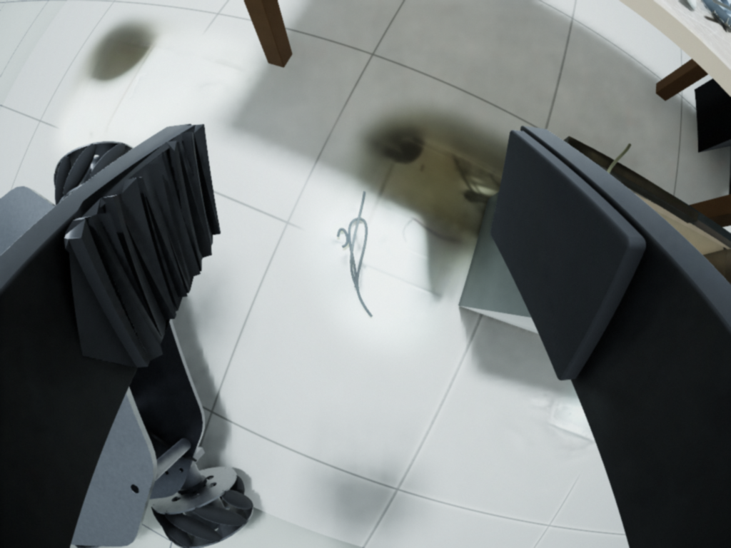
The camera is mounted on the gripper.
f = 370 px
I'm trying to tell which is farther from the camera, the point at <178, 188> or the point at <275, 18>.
The point at <275, 18>.
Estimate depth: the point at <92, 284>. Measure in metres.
Roughly 0.040 metres.
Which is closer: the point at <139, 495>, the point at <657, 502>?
The point at <657, 502>.
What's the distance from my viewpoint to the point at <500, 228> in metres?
Roughly 0.081 metres.
